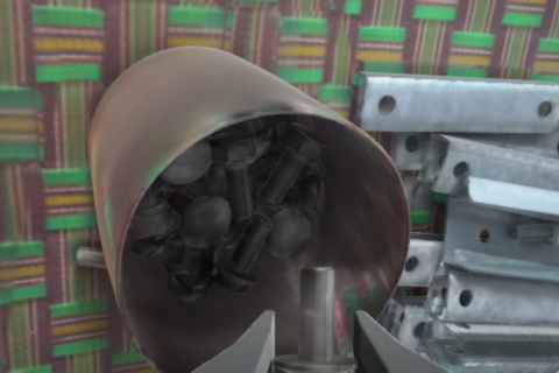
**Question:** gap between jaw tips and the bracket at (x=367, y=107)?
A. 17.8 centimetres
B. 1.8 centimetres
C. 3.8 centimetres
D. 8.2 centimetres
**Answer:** A. 17.8 centimetres

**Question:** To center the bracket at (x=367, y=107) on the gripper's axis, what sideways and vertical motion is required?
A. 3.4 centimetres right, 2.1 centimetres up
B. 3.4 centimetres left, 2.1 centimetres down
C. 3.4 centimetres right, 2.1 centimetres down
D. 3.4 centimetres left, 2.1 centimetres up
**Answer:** A. 3.4 centimetres right, 2.1 centimetres up

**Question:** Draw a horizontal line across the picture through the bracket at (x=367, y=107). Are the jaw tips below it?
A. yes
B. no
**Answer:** A. yes

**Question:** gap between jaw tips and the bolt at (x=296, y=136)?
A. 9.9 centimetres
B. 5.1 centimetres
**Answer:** A. 9.9 centimetres

